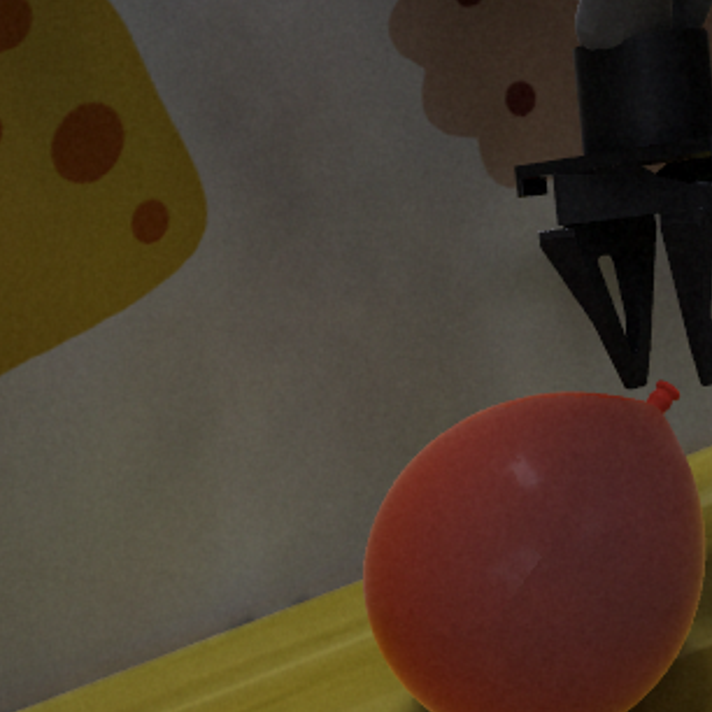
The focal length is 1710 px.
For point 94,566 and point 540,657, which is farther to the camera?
point 94,566

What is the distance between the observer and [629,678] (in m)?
0.637

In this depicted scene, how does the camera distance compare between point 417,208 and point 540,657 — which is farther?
point 417,208

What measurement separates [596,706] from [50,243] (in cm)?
33.3

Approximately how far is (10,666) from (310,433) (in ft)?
0.619

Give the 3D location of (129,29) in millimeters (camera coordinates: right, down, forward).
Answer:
(-101, -144, 774)

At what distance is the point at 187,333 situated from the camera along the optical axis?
0.823 metres

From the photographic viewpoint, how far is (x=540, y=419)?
655mm

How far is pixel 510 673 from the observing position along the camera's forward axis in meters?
0.624

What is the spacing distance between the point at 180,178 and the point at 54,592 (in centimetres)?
21.2

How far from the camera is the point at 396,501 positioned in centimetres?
66.2

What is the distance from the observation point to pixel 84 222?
793 millimetres

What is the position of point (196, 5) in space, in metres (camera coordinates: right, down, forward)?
(-0.071, -0.156, 0.782)

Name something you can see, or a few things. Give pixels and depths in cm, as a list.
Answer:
- inflated red balloon (578, 554): 62.0 cm

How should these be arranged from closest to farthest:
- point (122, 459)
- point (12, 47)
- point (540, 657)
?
point (540, 657) → point (12, 47) → point (122, 459)

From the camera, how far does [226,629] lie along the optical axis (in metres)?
0.873

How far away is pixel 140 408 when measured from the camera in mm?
826

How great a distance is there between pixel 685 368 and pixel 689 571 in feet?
1.009
